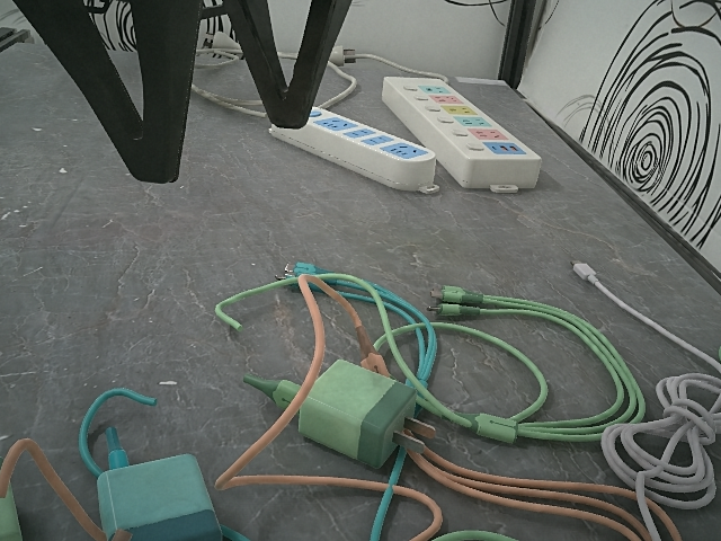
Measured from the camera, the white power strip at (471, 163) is 26.4 inches away.
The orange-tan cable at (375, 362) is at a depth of 14.9 inches.
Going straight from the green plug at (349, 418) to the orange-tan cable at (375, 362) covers 1.9 inches.
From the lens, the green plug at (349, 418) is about 13.3 inches away.
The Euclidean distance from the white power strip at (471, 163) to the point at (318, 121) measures 6.5 inches.
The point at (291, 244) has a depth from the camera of 21.6 inches.
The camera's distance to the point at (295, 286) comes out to 19.2 inches.
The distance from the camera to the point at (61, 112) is 30.4 inches.
